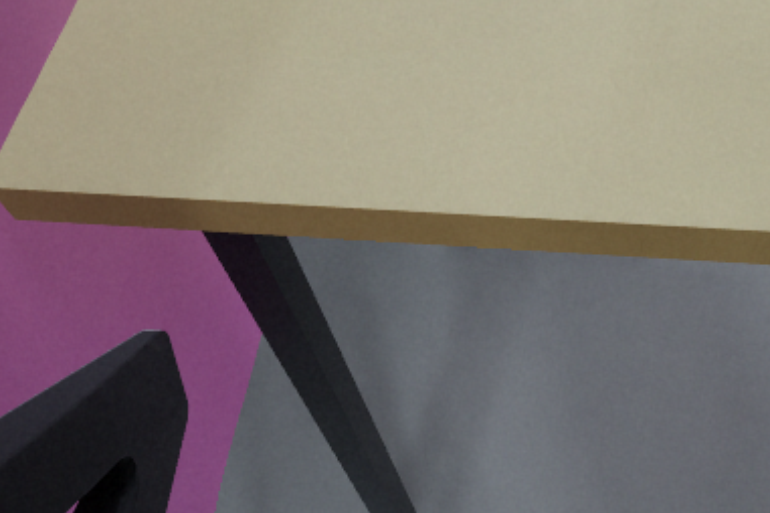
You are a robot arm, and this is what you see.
<question>Teleop check — nudging the hand 0.1 metres forward, would it still be short of the surface at (399, 154)?
A: No
B: Yes</question>
<answer>B</answer>
<question>The surface at (98, 204) left of the gripper?
A: No
B: Yes</question>
<answer>B</answer>
<question>You're trying to reach the surface at (399, 154). Move left or right?
A: right
B: left</question>
<answer>B</answer>
<question>Report the distance the surface at (98, 204) lies ahead of the fingertips along the gripper's heading.
A: 0.244 metres
B: 0.446 metres</question>
<answer>A</answer>
